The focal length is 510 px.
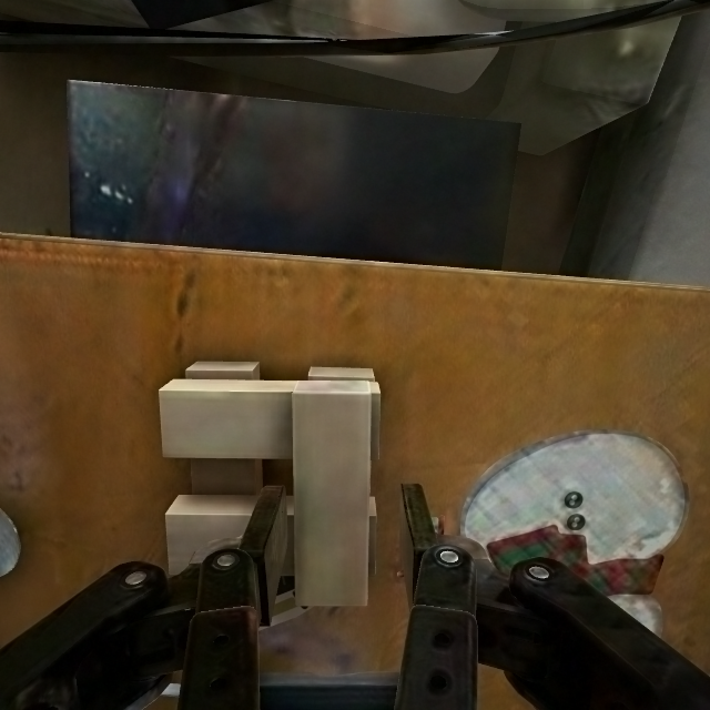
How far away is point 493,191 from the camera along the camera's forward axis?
0.701m

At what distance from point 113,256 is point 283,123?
561mm

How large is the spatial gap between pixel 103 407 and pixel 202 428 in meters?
0.057

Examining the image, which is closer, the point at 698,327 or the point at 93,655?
the point at 93,655

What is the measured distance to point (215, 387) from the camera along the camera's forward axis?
0.173m

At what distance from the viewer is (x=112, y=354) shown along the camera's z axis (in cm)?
19.8

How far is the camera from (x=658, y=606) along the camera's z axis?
0.223 metres

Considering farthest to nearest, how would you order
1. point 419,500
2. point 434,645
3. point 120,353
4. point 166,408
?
point 120,353, point 166,408, point 419,500, point 434,645

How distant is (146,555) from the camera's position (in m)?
0.215

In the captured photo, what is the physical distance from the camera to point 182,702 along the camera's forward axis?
7.4cm

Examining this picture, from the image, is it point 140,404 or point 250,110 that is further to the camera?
point 250,110

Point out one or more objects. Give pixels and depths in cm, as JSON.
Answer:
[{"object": "wooden block", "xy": [343, 474], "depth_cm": 16.0}]

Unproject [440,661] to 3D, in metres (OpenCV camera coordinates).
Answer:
(0.014, 0.049, 0.080)

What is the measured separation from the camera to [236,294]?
0.194 metres

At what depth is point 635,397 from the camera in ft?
0.668

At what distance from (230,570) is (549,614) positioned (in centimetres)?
6.7

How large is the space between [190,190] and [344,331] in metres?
0.588

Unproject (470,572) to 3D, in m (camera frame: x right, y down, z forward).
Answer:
(0.025, 0.047, 0.109)
